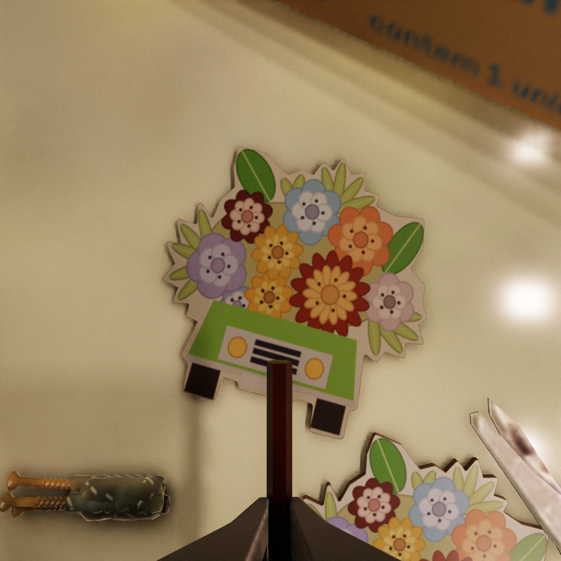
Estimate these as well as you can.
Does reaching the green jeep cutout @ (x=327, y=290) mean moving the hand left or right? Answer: It's right for the green jeep cutout @ (x=327, y=290).
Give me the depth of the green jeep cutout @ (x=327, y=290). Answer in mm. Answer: 188 mm.
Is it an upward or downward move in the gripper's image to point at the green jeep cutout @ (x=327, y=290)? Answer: Up, in the camera frame.
